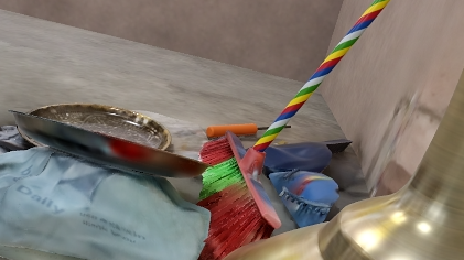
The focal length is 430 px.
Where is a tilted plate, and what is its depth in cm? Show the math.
Pixel: (119, 155)
Endpoints: (16, 124), (200, 174)
Span in the image = √((200 - 16)² + (174 - 124)²) = 191 px
True span ≈ 22.3 cm
Distance = focal length × true span / span in the image = 430 × 22.3 / 191 = 50.2 cm
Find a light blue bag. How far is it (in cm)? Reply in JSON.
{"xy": [94, 221], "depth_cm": 45.3}
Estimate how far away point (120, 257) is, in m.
0.453
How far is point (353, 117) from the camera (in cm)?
121.8
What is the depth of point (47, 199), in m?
0.453
